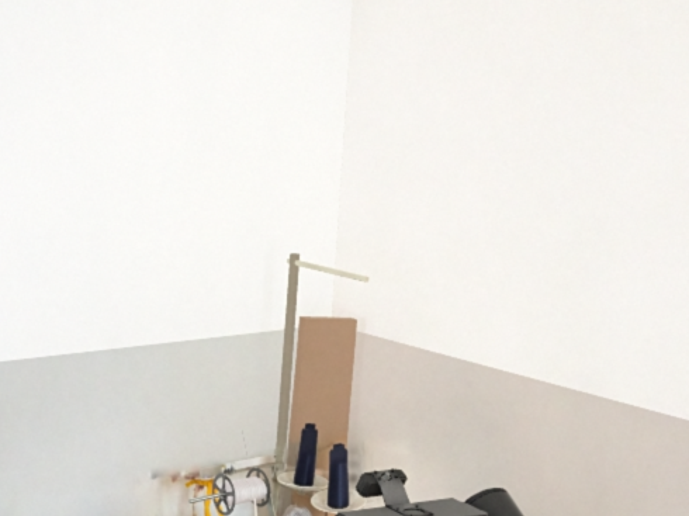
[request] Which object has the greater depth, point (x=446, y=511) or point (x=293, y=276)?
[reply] Point (x=293, y=276)
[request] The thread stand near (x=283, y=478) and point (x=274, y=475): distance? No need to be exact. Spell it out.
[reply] Eight centimetres
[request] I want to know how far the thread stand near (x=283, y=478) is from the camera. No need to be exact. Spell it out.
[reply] Three hundred ninety-two centimetres
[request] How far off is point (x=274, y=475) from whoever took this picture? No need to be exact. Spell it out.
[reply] Three hundred ninety-nine centimetres
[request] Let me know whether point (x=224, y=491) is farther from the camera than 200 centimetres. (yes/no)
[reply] Yes
